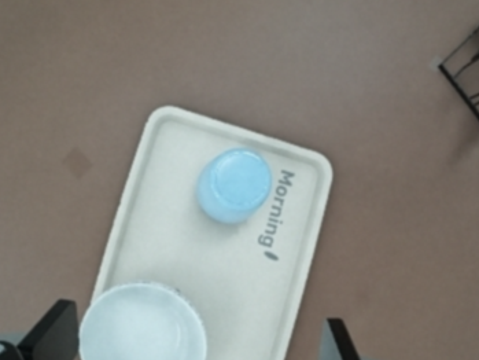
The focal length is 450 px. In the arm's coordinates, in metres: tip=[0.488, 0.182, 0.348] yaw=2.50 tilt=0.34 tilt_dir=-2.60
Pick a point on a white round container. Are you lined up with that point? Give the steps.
White round container: at (151, 320)
Where the gripper would land: (185, 266)
Gap right in the picture ≈ -0.032 m
Gap up in the picture ≈ -0.058 m
Picture right, in the arm's axes = (cos(yaw), sin(yaw)) = (cos(2.50), sin(2.50)) = (-0.801, 0.598)
Picture up, in the arm's axes = (-sin(yaw), cos(yaw)) = (-0.598, -0.801)
Move = gap right × picture right + gap up × picture up = -0.032 × (-0.801, 0.598) + (-0.058) × (-0.598, -0.801) = (0.060, 0.027) m
New position = tip + move = (0.488, 0.182) + (0.060, 0.027) = (0.548, 0.209) m
Distance to move = √(0.060² + 0.027²) = 0.066 m
Lined up (within 0.02 m)? 0.066 ≥ 0.02, so no
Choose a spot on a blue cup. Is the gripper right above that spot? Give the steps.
Blue cup: at (223, 194)
Where the gripper would land: (185, 266)
Gap right in the picture ≈ 0.028 m
Gap up in the picture ≈ 0.072 m
Picture right, in the arm's axes = (cos(yaw), sin(yaw)) = (cos(2.50), sin(2.50)) = (-0.801, 0.598)
Picture up, in the arm's axes = (-sin(yaw), cos(yaw)) = (-0.598, -0.801)
Move = gap right × picture right + gap up × picture up = 0.028 × (-0.801, 0.598) + 0.072 × (-0.598, -0.801) = (-0.065, -0.041) m
New position = tip + move = (0.488, 0.182) + (-0.065, -0.041) = (0.423, 0.141) m
Distance to move = √((-0.065)² + (-0.041)²) = 0.077 m
Lined up (within 0.02 m)? 0.077 ≥ 0.02, so no
